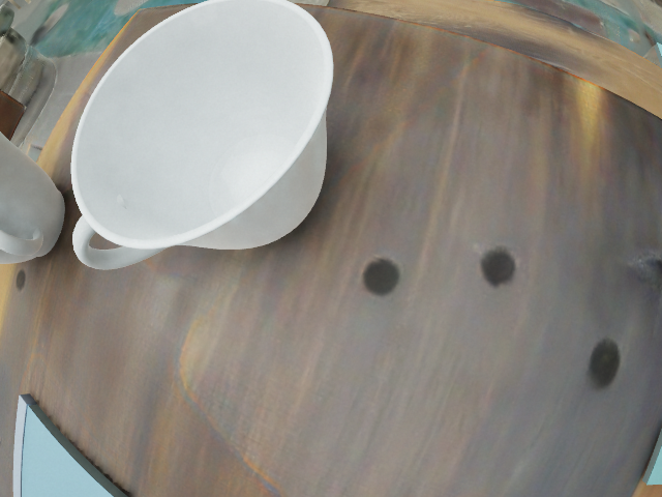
* **measured distance the spot at (197,57) to the white cup at (224,112) (centimetres):** 3.3
* **est. distance the spot at (297,55) to the spot at (8,136) (centimetres):** 78.6
* **Euclidean distance the spot at (532,27) to the spot at (145,79) (centimetres):** 72.0
* **viewer distance to the white cup at (224,112) (centimetres):** 14.1
* **true distance the spot at (28,246) to the spot at (93,118) (centimetres):** 8.5
* **measured depth of the spot at (197,57) (centimetres):** 11.1
* **depth at the spot at (297,55) (centimetres):** 9.9
* **closer to viewer the spot at (93,118) vs the spot at (532,27):** spot at (93,118)
